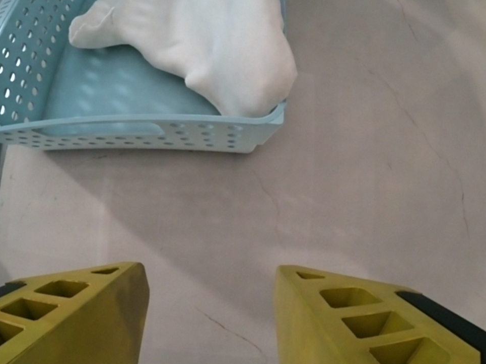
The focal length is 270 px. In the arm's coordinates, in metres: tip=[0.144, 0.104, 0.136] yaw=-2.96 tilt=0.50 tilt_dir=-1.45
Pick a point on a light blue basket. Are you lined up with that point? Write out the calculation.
Light blue basket: pixel (95, 111)
Going straight down, the gripper lands at: (218, 244)
Offset right in the picture ≈ -0.107 m
Offset up in the picture ≈ 0.112 m
Picture right, in the arm's axes = (cos(yaw), sin(yaw)) = (cos(-2.96), sin(-2.96)) = (-0.984, -0.181)
Picture up, in the arm's axes = (-sin(yaw), cos(yaw)) = (0.181, -0.984)
Move = offset right × picture right + offset up × picture up = -0.107 × (-0.984, -0.181) + 0.112 × (0.181, -0.984) = (0.126, -0.091) m
New position = tip + move = (0.144, 0.104) + (0.126, -0.091) = (0.270, 0.013) m
Length of the move = √(0.126² + (-0.091)²) = 0.155 m
Lined up (within 0.02 m)? 0.155 ≥ 0.02, so no
